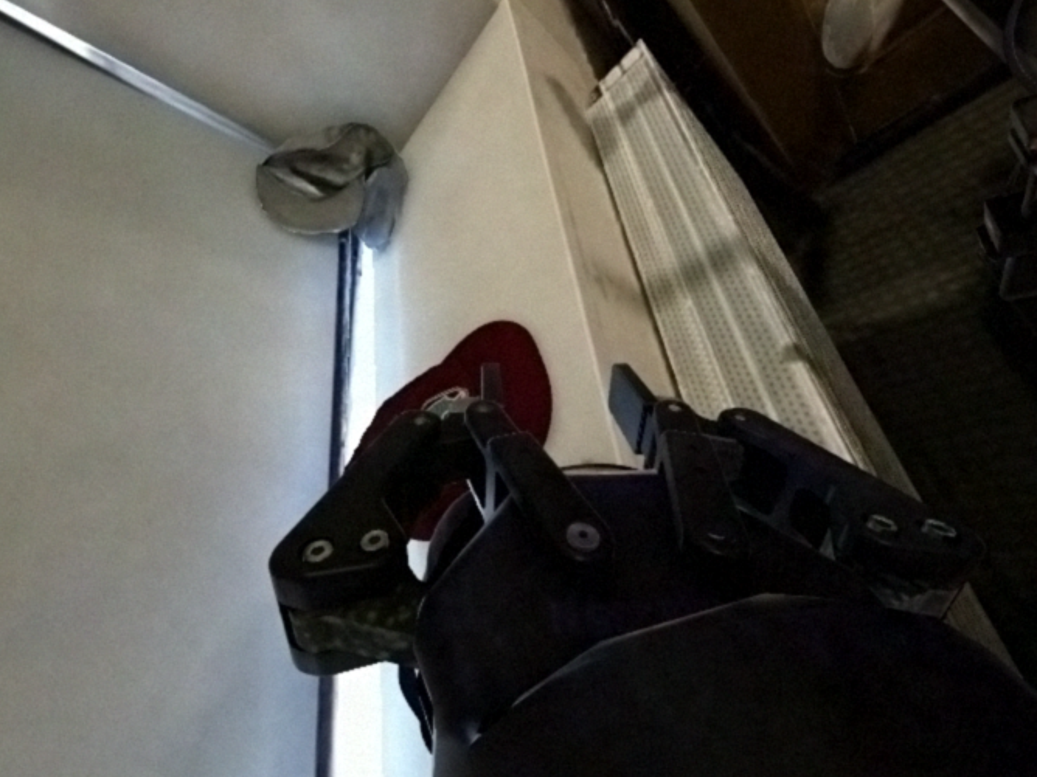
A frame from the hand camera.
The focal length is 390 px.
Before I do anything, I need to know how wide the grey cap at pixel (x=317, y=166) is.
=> 23.5 cm
